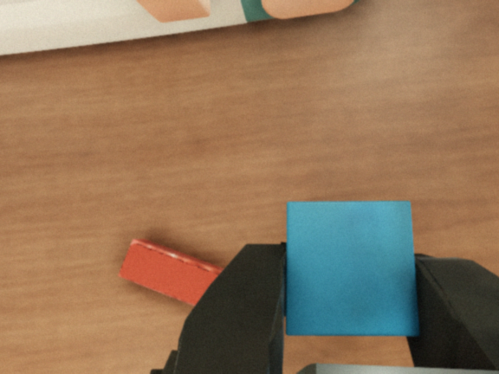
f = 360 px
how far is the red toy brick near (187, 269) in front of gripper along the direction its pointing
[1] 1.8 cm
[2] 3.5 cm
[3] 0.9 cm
2
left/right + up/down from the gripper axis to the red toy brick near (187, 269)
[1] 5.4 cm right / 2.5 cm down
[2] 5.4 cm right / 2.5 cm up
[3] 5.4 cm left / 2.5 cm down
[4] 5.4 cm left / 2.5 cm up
3
